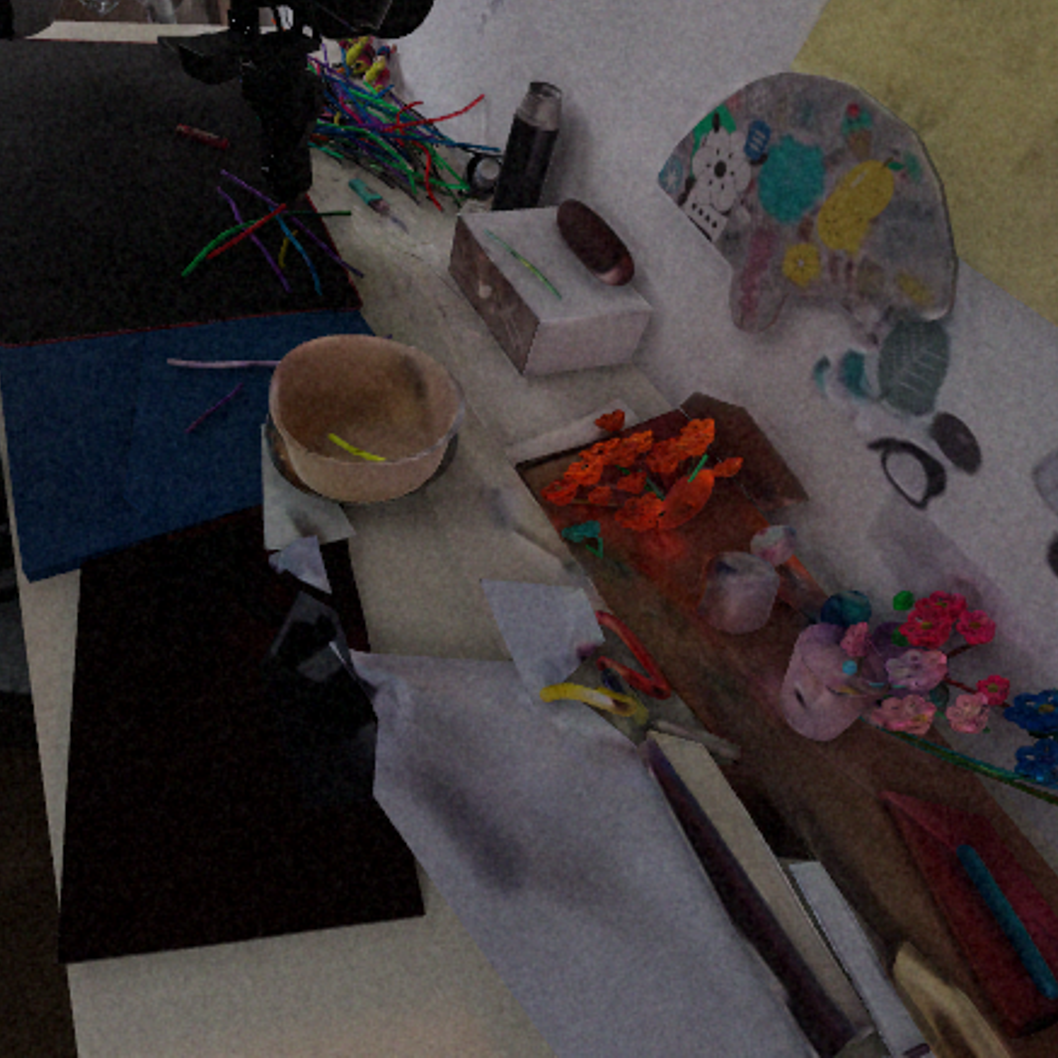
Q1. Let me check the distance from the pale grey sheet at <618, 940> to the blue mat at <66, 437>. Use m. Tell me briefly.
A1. About 0.626 m.

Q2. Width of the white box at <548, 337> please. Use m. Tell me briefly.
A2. About 0.144 m, judging by the image.

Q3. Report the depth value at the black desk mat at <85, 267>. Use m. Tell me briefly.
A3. Looks like 0.806 m.

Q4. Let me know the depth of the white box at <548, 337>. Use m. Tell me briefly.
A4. Approximately 0.799 m.

